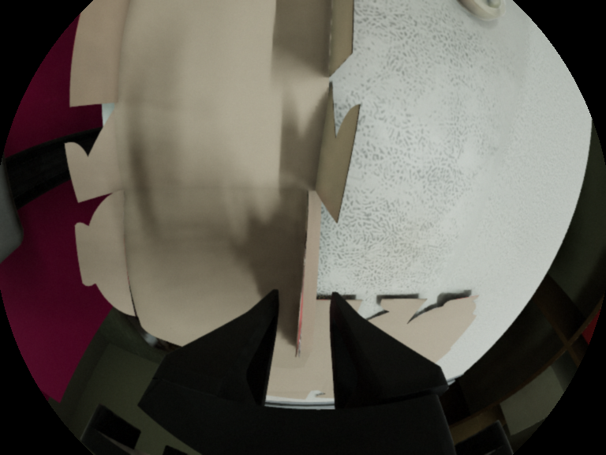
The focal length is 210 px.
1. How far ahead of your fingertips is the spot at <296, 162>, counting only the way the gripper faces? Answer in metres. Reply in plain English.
The remaining forward travel before the fingers are even with the spot at <296, 162> is 0.055 m.
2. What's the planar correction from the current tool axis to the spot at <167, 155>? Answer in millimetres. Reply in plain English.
To line the gripper up with the spot at <167, 155> in its own frame, it should move 106 mm to the left and 81 mm up.
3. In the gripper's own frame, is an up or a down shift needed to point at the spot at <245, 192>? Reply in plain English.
To aim directly at the spot at <245, 192>, the end effector must shift, in its own frame, up.
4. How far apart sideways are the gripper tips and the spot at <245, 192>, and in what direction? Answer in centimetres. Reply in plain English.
I need to move sideways to line up with the spot at <245, 192>, and the move is 4.4 cm to the left.
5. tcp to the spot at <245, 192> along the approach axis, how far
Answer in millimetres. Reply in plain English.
The gripper's remaining advance to be level with the spot at <245, 192> is 54 mm.
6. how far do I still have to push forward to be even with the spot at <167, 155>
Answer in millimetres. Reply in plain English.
The forward distance from the fingertips along the gripper's pointing direction to the spot at <167, 155> is 51 mm.
